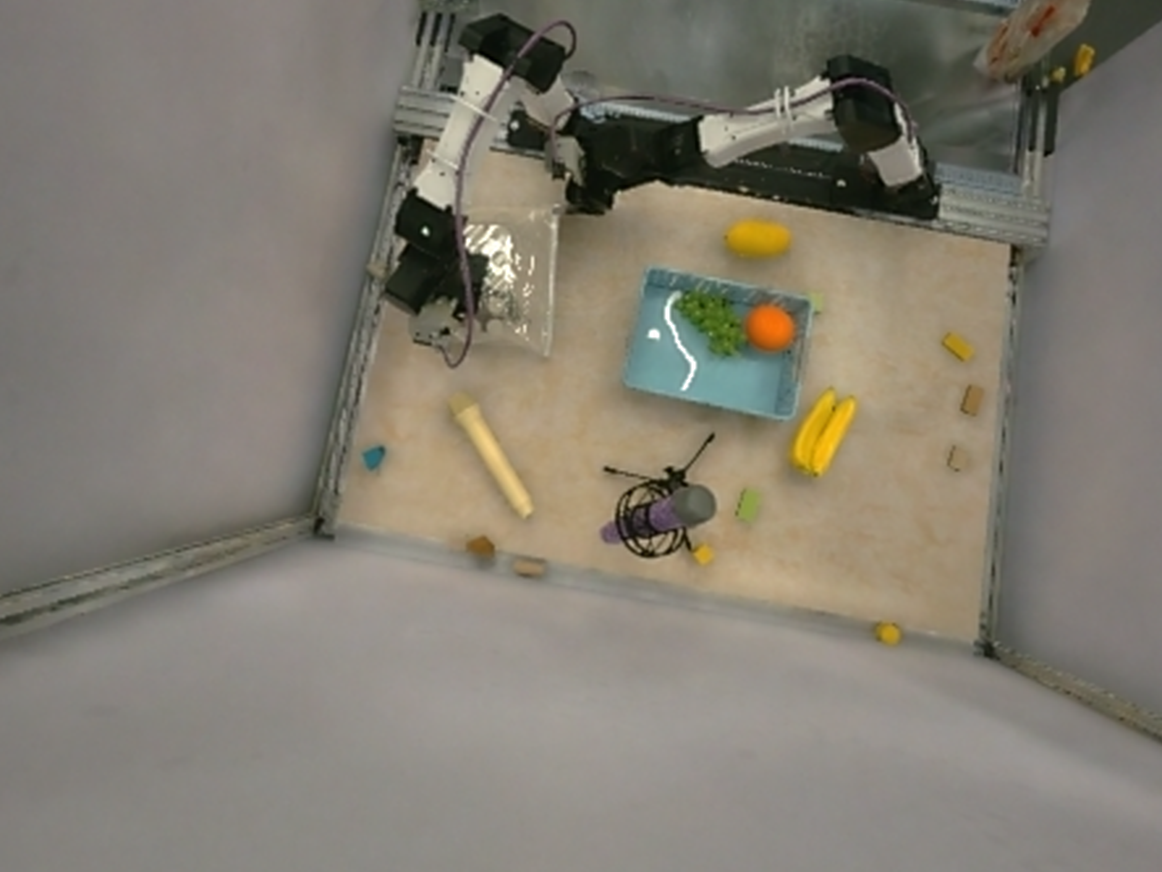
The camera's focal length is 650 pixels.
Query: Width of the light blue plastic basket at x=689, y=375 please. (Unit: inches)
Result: 12 inches.
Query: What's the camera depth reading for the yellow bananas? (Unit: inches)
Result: 43 inches.
